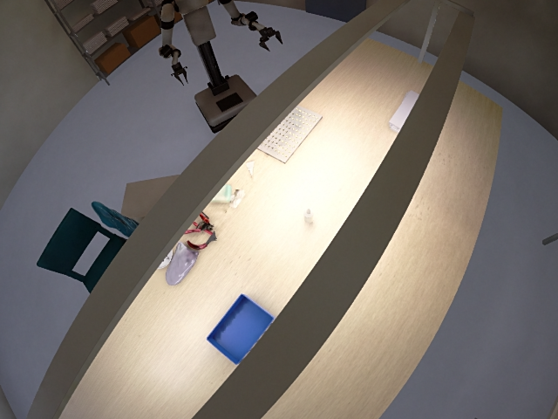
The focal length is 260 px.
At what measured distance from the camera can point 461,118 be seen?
1075 millimetres

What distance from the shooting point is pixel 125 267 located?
46.5 centimetres

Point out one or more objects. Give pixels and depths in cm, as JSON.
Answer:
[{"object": "dark teal chair", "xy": [57, 255], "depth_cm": 102.3}, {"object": "grey jewellery display board", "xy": [267, 150], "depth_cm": 108.1}]

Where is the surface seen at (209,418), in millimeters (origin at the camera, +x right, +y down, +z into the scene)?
(-124, 372, 337)

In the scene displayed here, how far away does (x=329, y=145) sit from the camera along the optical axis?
1074 millimetres

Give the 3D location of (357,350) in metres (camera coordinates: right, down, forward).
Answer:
(0.269, 0.479, 0.751)

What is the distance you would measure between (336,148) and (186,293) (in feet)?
2.801

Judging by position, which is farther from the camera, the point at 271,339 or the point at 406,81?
the point at 406,81

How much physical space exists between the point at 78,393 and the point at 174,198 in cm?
118.4

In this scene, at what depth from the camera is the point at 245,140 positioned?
0.552 metres

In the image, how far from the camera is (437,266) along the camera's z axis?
0.823 metres

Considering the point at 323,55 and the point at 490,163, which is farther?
the point at 490,163

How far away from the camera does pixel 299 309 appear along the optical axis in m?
0.405

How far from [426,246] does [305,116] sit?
0.775 meters

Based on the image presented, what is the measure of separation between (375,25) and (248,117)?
0.638 m

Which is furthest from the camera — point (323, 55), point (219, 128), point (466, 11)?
point (219, 128)

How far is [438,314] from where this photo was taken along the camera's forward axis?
2.476ft

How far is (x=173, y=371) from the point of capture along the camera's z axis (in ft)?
2.536
